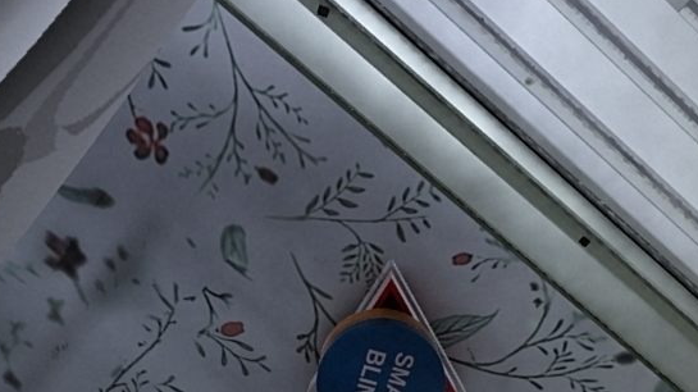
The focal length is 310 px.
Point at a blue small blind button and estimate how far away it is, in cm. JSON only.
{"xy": [372, 372], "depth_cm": 11.7}
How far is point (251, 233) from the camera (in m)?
0.131
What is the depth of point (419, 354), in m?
0.116
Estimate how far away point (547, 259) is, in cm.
15.4
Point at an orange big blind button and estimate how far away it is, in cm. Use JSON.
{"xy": [392, 314], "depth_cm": 12.2}
